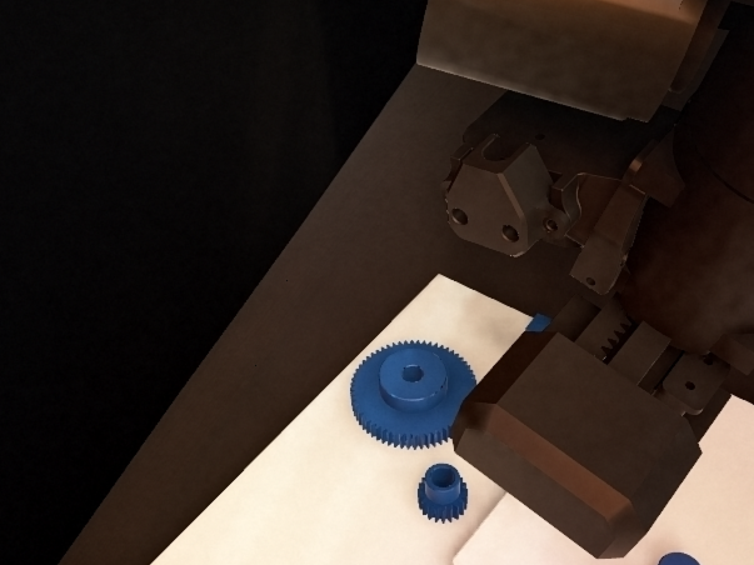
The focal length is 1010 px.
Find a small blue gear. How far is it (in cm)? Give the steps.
Location: (437, 498)
Endpoints: (442, 463), (442, 522)
Size in the image = 522 - 463 = 59 px
Real size ≈ 2.7 cm
Distance from the camera = focal length * real size / size in the image = 1010 * 2.7 / 59 = 46.2 cm
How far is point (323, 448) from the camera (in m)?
0.495
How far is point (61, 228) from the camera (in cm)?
101.0
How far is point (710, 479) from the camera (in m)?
0.440
